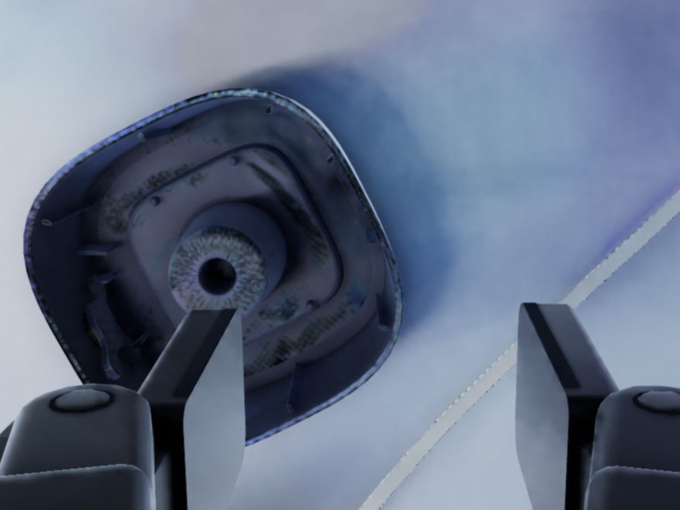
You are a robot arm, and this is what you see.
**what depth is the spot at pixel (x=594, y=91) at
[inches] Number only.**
10.5

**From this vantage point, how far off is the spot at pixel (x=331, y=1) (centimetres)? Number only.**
26.3

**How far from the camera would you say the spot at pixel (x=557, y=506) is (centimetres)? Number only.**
10.0

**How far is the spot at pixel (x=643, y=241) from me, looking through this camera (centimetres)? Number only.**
27.1

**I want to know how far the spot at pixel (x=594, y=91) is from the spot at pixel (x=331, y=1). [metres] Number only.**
0.076

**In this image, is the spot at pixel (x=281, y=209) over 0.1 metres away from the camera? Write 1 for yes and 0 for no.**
1

